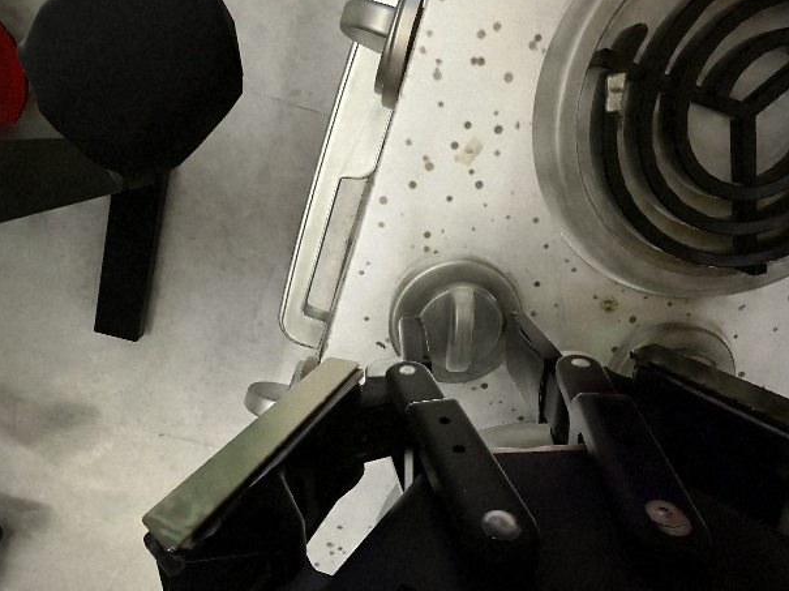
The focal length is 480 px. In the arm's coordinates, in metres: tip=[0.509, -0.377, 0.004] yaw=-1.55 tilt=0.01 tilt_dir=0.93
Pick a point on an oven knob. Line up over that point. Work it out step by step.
Oven knob: at (373, 30)
Where the gripper would land: (460, 329)
Error right in the image ≈ -0.029 m
Error up in the image ≈ 0.109 m
Image right, in the arm's axes = (cos(yaw), sin(yaw)) = (cos(-1.55), sin(-1.55)) = (0.021, -1.000)
Image up, in the arm's axes = (-sin(yaw), cos(yaw)) = (1.000, 0.021)
Move = error right · image right + error up · image up = -0.029 · (0.021, -1.000) + 0.109 · (1.000, 0.021) = (0.108, 0.031) m
New position = tip + move = (0.509, -0.377) + (0.108, 0.031) = (0.617, -0.346) m
Distance to move = √(0.108² + 0.031²) = 0.112 m
Lined up before moving (within 0.02 m)? 0.112 ≥ 0.02, so no
